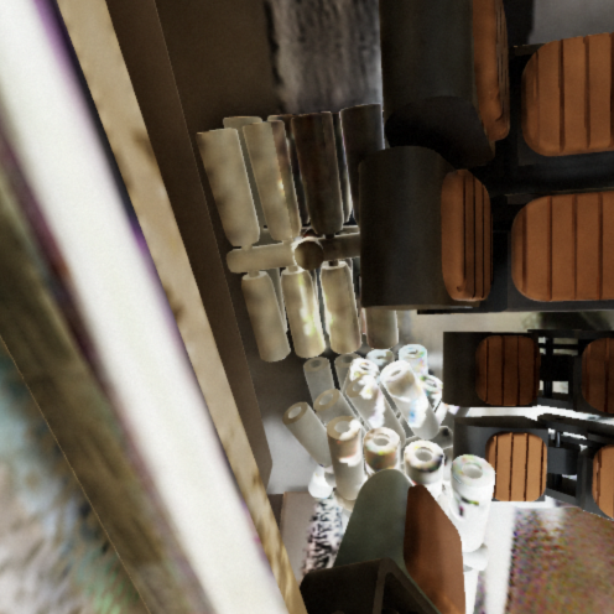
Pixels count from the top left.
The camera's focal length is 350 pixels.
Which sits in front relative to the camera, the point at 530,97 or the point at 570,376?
The point at 530,97

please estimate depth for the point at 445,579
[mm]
58 millimeters

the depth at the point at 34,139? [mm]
19 millimeters

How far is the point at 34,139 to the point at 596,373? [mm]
103 millimeters

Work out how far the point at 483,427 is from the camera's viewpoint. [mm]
86 millimeters

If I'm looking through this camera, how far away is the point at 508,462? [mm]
82 millimeters

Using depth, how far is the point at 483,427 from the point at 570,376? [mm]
26 millimeters

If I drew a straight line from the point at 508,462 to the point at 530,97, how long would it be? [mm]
79 millimeters

